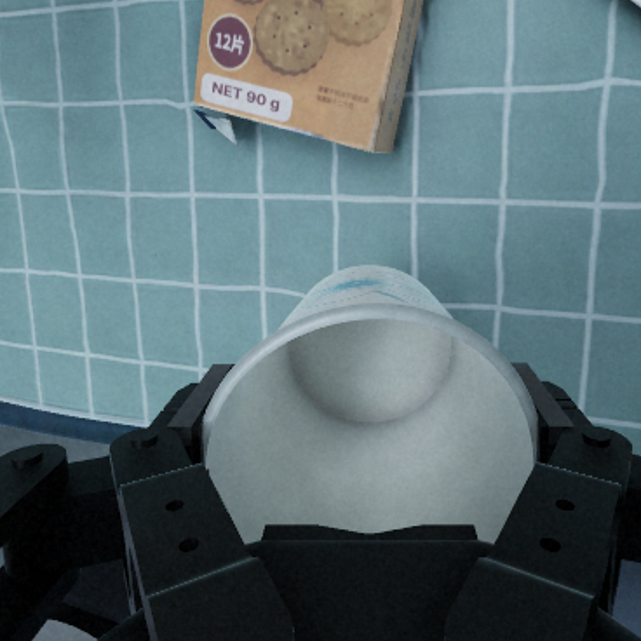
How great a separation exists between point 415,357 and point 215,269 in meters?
0.145

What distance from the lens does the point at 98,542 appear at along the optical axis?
0.107 meters

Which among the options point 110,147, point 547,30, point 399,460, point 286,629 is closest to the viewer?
point 286,629

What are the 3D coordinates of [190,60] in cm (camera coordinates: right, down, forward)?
(-6.4, -12.9, 27.2)

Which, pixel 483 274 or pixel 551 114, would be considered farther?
pixel 483 274

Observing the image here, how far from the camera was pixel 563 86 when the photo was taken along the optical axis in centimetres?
21.5

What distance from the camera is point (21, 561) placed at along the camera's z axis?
0.343ft

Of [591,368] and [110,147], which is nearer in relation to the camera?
[591,368]

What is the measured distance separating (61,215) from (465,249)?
0.226 m

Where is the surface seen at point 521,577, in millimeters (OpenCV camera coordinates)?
(22, 27, 62)

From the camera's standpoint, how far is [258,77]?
232 mm

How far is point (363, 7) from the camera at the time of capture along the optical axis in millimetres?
208

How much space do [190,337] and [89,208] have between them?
0.091 meters

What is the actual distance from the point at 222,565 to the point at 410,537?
28 mm

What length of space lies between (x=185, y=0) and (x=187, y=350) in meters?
0.180

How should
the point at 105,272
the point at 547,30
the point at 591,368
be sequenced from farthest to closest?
the point at 105,272
the point at 591,368
the point at 547,30

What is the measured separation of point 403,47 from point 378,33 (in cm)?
1.4

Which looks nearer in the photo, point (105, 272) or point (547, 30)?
point (547, 30)

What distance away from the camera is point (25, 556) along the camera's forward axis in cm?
10.4

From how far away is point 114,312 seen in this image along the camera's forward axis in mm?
331

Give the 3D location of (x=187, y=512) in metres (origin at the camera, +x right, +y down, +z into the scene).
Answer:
(-0.018, 0.025, 0.080)

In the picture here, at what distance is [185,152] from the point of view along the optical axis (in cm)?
28.7

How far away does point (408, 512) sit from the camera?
0.156 meters
